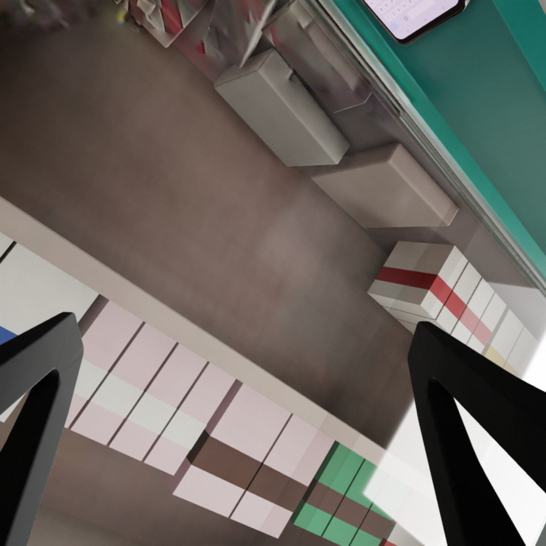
The spot at pixel (448, 492) is at a depth of 0.10 m.
Between the spot at pixel (47, 440) and the spot at pixel (525, 445), the object deeper in the scene is the spot at pixel (47, 440).
From the camera's viewpoint, the farther of the spot at pixel (71, 367) and the spot at pixel (382, 22) is the spot at pixel (382, 22).
Along the camera's viewing axis, the spot at pixel (437, 377) is 0.10 m out.
From the viewpoint of this photo, the spot at pixel (455, 530) is 0.10 m away.
